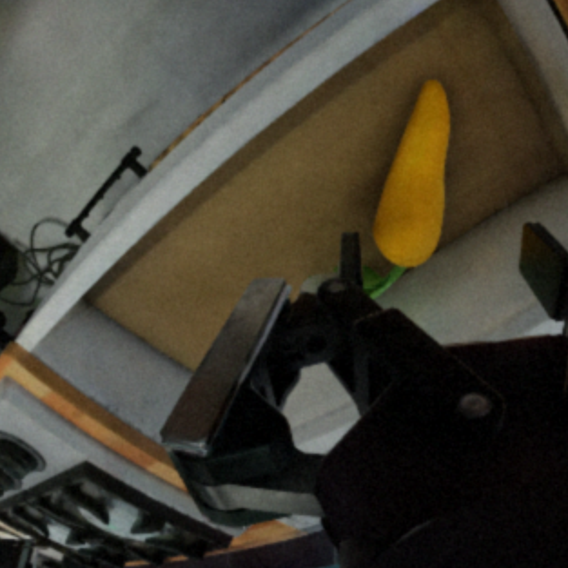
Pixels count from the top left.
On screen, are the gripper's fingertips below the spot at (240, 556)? No.
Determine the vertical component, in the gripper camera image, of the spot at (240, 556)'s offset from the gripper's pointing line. In the tool frame, the up-or-down offset from the tool line to the spot at (240, 556) is 34.7 cm down.
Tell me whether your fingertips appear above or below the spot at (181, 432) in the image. In the image, the fingertips are above the spot at (181, 432).
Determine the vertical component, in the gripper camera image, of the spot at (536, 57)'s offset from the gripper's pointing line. In the tool frame, the up-or-down offset from the tool line to the spot at (536, 57) is 7.3 cm up.
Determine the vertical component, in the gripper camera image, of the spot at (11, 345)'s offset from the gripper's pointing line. In the tool frame, the up-or-down offset from the tool line to the spot at (11, 345) is 7.5 cm down.
